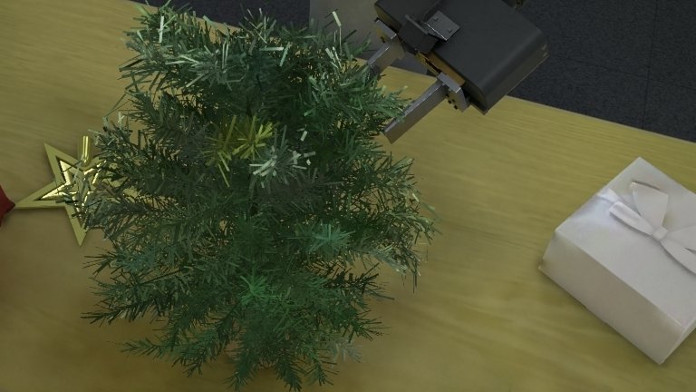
### does the camera sit more than 25 inches from pixel [662, 332]
Write 1 for yes and 0 for no.
1

### Find the real distance, not the image one, between the white gift box lid located at [649, 266] and pixel [483, 226].
about 8 inches

### Work out how much farther pixel [615, 111] lies from the camera than pixel [483, 226] does.
about 48 inches

### How far is the white gift box lid located at [649, 266] from me, looking through this camera?
about 37 inches

### How far is pixel [63, 137] from me, looking through this camera?
about 43 inches

### What's the camera depth reading for pixel [479, 106]?
about 32 inches

### Find the distance between pixel [660, 4] and the camera.
about 101 inches

### Tell me the distance from the viewpoint to pixel [455, 125].
about 45 inches

